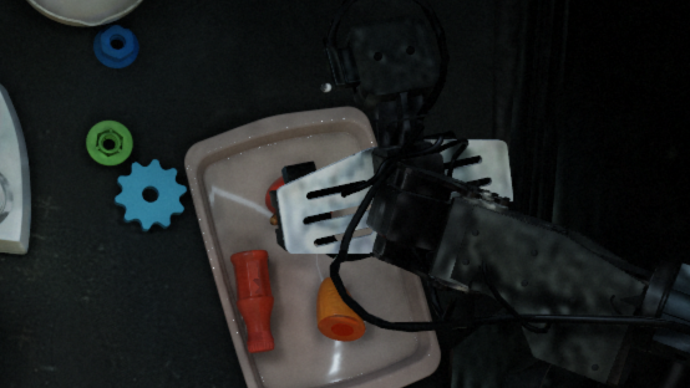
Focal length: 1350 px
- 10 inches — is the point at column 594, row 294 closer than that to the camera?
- No
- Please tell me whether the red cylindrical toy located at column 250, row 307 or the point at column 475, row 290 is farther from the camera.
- The red cylindrical toy located at column 250, row 307
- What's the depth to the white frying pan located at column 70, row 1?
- Around 40.0 inches
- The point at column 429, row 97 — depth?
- Around 31.5 inches
